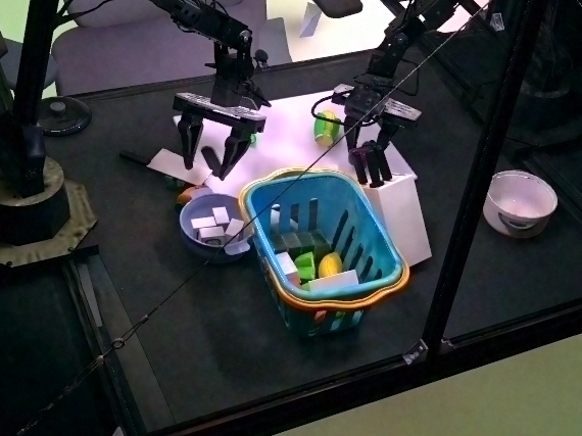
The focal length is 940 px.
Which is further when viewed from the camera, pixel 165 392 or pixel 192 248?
pixel 192 248

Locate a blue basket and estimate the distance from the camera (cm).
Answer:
[340, 187], 142.8 cm

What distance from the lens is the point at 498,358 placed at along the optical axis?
147.1 centimetres

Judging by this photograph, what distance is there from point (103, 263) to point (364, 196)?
0.408 meters

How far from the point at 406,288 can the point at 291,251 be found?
189 mm

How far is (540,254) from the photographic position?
5.022 feet

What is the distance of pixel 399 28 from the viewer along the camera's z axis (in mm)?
1505

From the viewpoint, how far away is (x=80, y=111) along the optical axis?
1669mm

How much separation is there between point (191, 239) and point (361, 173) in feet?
0.916

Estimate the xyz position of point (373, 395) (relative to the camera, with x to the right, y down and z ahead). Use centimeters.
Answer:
(11.6, 25.1, 132.2)

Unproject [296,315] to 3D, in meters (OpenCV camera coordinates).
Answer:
(0.008, 0.135, 1.300)

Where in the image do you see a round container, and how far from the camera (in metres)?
(514, 206), 1.607 metres

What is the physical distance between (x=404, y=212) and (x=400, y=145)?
0.992 feet

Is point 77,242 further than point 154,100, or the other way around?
point 154,100

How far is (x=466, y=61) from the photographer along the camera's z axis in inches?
76.26

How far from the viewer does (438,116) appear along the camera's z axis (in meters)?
1.783

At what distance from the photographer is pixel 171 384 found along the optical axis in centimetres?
127.1

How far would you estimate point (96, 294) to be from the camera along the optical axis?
4.516 feet

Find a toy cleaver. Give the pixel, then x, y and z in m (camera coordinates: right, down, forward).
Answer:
(163,158), at (-0.218, -0.102, 1.604)
